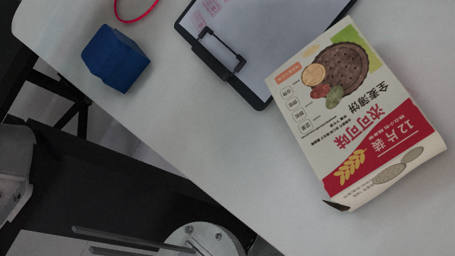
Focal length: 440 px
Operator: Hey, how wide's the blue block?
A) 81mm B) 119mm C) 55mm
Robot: A) 81mm
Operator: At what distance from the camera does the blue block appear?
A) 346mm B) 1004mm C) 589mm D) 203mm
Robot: C) 589mm
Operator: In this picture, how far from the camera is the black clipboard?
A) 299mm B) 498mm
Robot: B) 498mm
